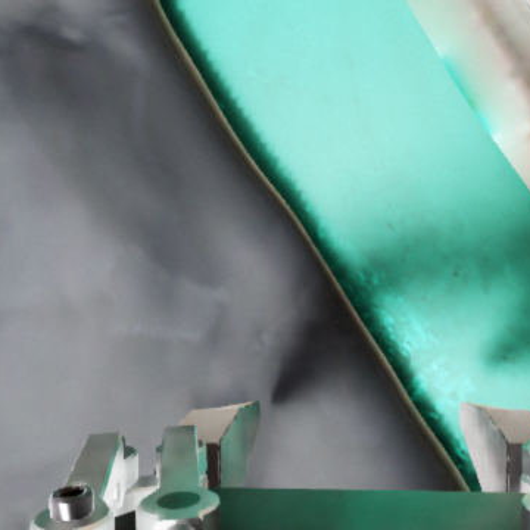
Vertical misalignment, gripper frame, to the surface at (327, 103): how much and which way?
Up: 9.9 cm.
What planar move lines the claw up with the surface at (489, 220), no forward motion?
Right: 4.4 cm, up: 5.8 cm.
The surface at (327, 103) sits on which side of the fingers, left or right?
Left.
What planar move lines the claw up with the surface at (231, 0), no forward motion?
Left: 4.4 cm, up: 13.5 cm.
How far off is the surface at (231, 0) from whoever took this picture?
22.9 cm.
